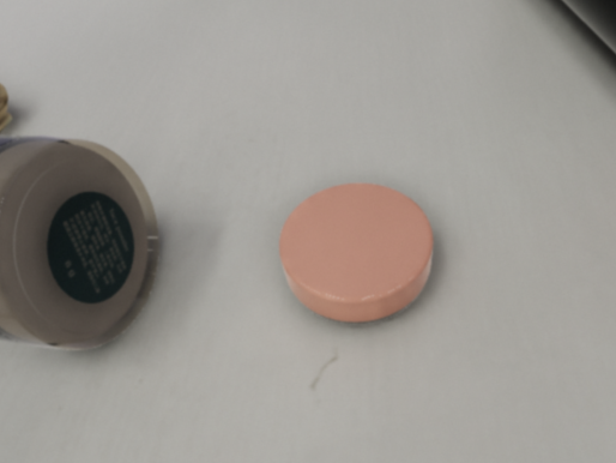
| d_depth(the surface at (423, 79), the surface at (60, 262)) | 4 inches. |
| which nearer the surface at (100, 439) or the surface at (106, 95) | The surface at (100, 439). |
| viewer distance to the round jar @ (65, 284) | 5 inches. |
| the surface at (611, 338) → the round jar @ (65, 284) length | 7 inches. |
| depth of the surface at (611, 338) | 5 inches. |
